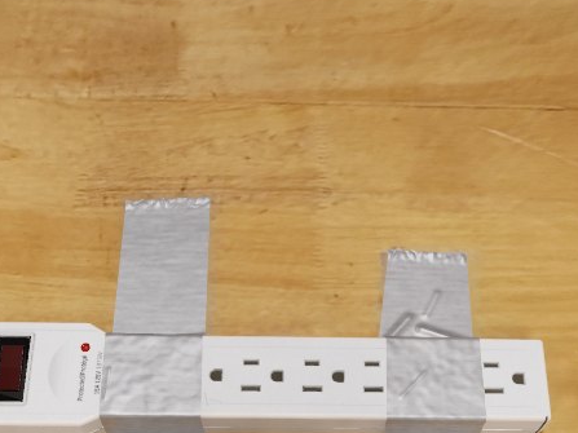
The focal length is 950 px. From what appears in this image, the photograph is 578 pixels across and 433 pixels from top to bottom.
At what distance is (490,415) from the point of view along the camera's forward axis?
1.412 ft

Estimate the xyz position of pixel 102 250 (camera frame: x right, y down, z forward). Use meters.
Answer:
(-0.098, 0.018, 0.497)

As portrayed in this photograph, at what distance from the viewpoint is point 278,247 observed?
0.502m

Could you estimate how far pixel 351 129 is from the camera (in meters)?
0.542

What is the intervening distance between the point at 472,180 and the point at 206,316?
16.7 centimetres

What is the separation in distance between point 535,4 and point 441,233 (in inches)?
6.98

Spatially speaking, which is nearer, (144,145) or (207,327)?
(207,327)

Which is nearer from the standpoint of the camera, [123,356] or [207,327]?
[123,356]

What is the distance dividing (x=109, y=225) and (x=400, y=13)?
0.223 meters

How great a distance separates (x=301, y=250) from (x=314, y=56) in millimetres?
130

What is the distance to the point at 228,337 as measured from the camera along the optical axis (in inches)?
17.50

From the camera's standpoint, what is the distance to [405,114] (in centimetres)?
54.9

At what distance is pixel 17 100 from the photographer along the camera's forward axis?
1.782ft

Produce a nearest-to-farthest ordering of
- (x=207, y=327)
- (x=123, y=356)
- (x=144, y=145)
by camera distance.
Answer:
(x=123, y=356) → (x=207, y=327) → (x=144, y=145)

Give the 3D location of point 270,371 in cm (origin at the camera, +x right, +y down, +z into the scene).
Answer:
(-0.8, 7.2, 43.7)

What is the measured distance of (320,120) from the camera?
0.544 metres

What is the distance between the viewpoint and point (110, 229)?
1.651 ft

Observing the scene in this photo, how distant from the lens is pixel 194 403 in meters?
0.427

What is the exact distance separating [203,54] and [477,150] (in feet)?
0.554

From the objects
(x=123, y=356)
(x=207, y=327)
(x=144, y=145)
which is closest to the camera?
(x=123, y=356)

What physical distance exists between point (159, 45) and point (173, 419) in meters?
0.240

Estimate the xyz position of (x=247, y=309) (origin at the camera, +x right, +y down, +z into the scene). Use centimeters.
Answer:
(-2.1, 4.8, 48.3)
